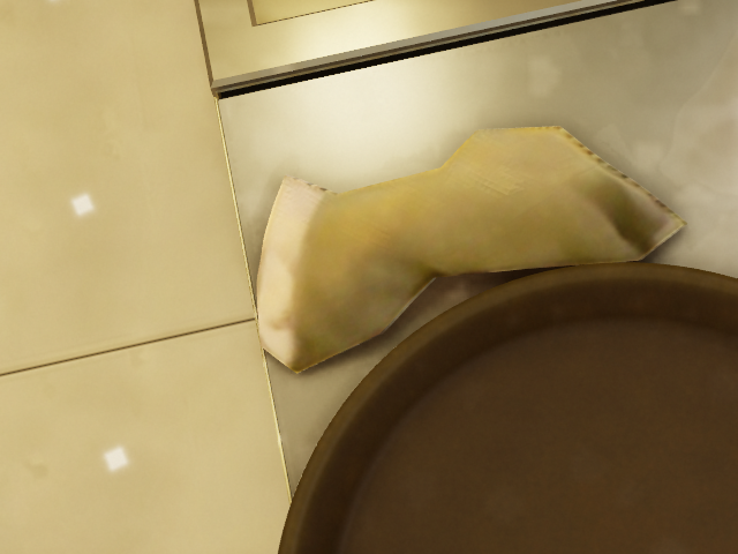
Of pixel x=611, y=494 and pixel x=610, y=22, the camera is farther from pixel x=610, y=22.
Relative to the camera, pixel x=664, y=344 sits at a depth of 0.587 m.
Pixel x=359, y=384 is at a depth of 0.568 m.
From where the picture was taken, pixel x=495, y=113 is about 0.646 m away.
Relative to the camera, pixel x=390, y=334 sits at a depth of 0.603 m.
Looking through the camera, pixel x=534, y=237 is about 0.588 m away.
